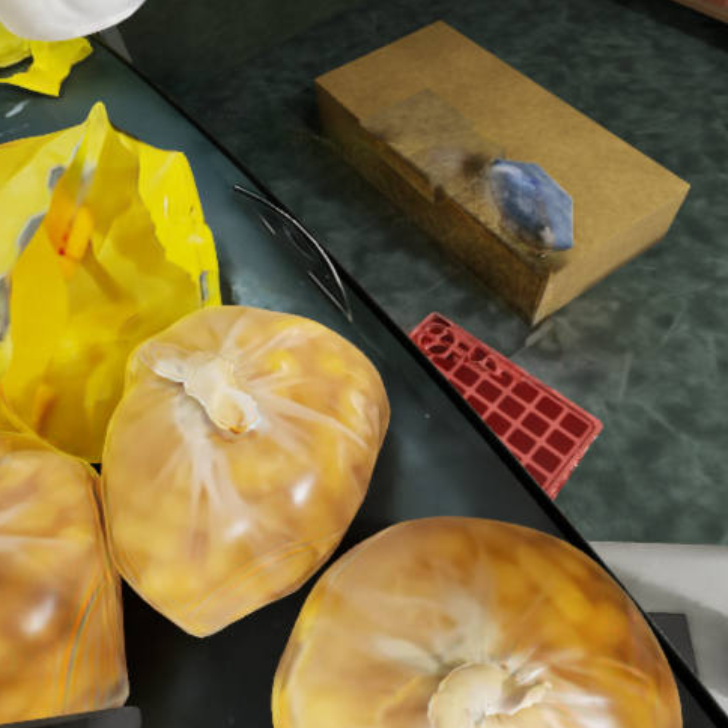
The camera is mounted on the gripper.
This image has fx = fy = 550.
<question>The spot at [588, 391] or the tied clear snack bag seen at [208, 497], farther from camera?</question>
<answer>spot at [588, 391]</answer>
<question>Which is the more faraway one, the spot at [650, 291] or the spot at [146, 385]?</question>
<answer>spot at [650, 291]</answer>
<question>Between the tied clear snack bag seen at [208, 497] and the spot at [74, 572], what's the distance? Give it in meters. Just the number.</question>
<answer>0.065</answer>
